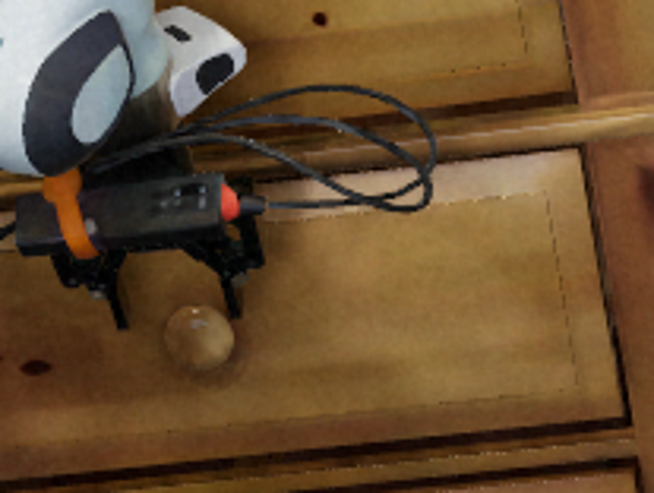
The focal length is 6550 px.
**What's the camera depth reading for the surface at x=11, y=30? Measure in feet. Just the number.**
13

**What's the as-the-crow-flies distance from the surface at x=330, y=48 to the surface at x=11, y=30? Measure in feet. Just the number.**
1

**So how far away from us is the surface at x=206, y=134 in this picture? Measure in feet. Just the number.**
14

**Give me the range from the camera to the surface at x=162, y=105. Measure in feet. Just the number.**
14

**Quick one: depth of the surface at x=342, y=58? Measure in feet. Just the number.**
14

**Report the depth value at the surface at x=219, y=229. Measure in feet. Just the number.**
13

